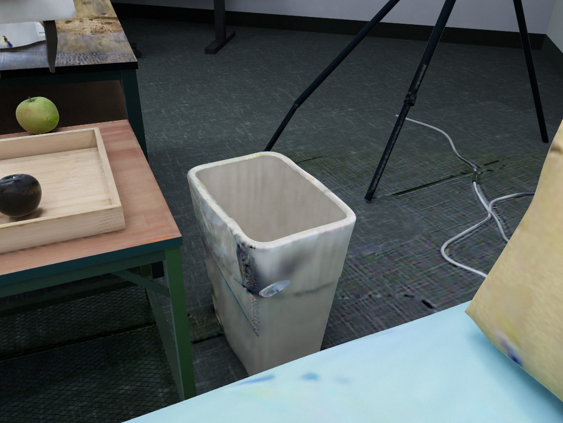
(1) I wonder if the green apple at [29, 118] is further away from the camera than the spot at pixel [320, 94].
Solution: no
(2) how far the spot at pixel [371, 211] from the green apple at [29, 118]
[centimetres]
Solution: approximately 108.0 cm
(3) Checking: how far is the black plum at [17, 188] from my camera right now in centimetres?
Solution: approximately 63.1 cm
